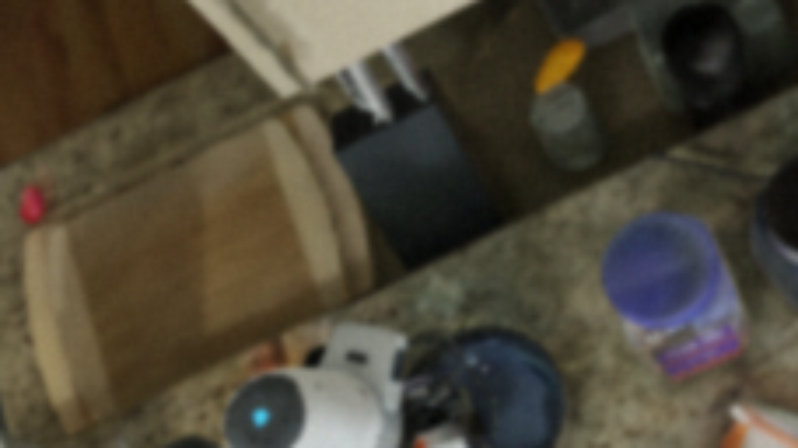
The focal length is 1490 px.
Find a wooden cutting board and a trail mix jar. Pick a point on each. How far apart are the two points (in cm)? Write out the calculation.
Wooden cutting board: at (36, 243), depth ~ 193.1 cm
Trail mix jar: at (719, 327), depth ~ 145.7 cm
Offset across the image ~ 85.5 cm
Depth offset = 193.1 - 145.7 = 47.4 cm
Total distance = sqrt(offset across the image**2 + depth offset**2) = sqrt(85.5**2 + 47.4**2) = 97.8 cm
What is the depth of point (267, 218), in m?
1.846
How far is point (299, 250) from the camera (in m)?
1.819
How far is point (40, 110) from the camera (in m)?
3.123
